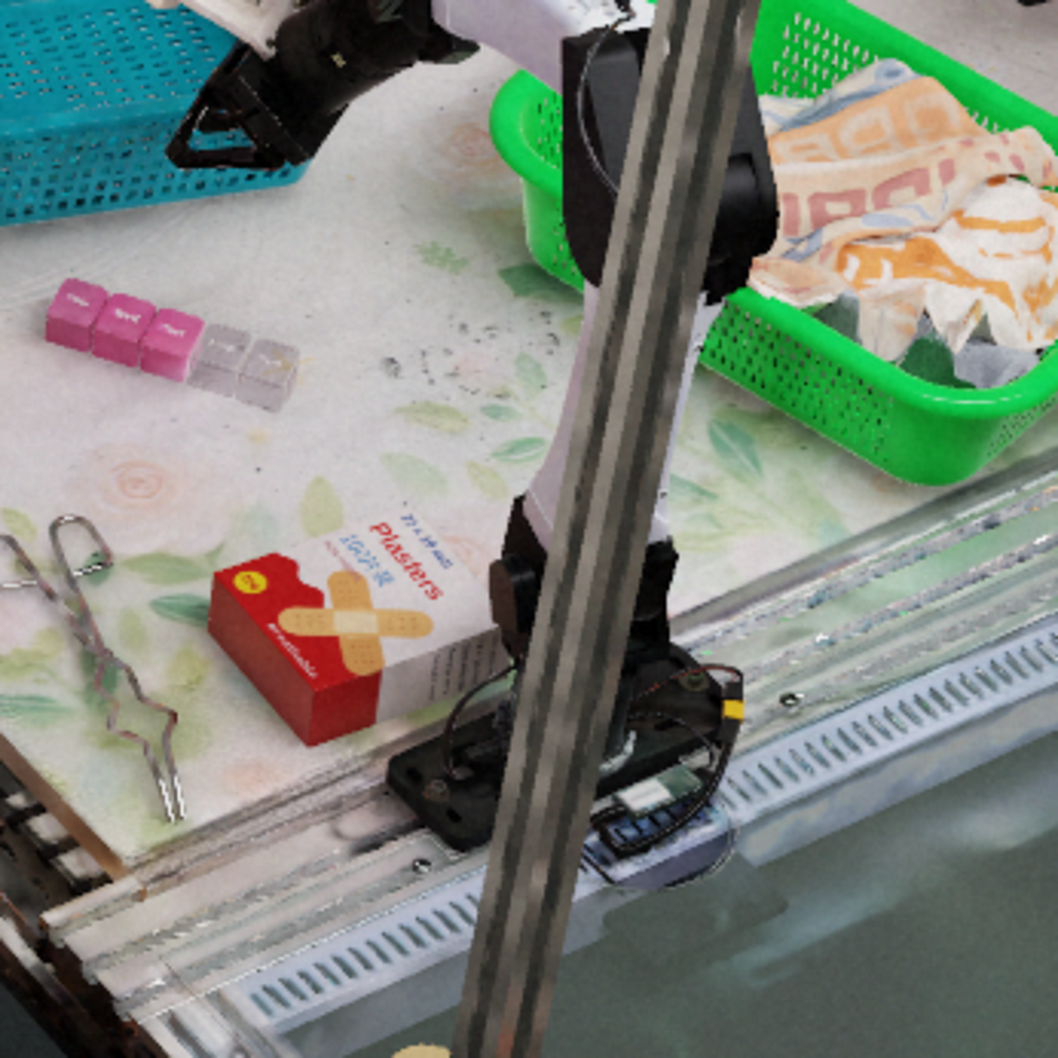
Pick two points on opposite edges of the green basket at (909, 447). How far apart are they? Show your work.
Actual span: about 19.0 cm
Opposite edges: (706, 365), (1036, 421)
Span in pixels = sqrt((1036 - 706)^2 + (421 - 365)^2) = 335 px
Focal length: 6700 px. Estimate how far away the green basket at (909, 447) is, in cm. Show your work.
Depth = focal length * actual span / span in pixels = 6700 * 19.0 / 335 = 380.0 cm
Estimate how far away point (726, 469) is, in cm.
379.2
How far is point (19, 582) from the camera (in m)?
3.657
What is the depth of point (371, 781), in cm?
358.1
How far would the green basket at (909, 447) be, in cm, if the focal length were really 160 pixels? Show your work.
Depth = focal length * actual span / span in pixels = 160 * 19.0 / 335 = 9.1 cm
